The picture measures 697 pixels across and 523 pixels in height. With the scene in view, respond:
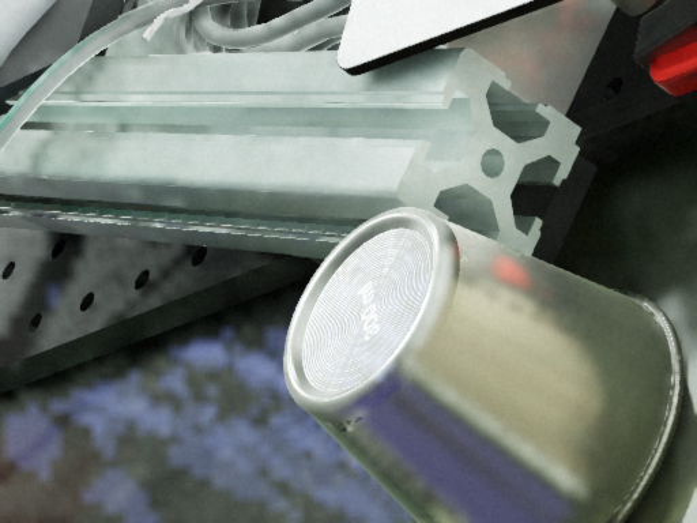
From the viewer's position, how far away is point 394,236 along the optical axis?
574 millimetres

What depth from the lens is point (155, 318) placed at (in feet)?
2.451

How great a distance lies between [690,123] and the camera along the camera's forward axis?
61.4cm

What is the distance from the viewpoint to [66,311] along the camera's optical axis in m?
0.781

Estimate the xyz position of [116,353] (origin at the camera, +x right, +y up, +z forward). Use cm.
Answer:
(-6.5, -2.6, 76.8)

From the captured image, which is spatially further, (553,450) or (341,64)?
(341,64)

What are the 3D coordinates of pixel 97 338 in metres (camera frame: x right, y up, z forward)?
(-0.070, -0.021, 0.765)

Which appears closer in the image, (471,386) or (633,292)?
(471,386)

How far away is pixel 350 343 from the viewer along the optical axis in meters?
0.567

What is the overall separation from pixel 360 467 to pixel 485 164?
3.14 inches

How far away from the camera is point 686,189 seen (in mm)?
607

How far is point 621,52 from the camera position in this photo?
63.5 centimetres

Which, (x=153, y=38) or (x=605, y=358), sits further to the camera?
(x=153, y=38)

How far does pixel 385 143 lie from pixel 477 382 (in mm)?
86

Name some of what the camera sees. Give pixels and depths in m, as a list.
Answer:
- metallic cup (379, 356): 0.556 m

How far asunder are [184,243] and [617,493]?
21.3cm

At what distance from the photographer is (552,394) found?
55.8cm

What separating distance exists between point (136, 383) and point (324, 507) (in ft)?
0.375
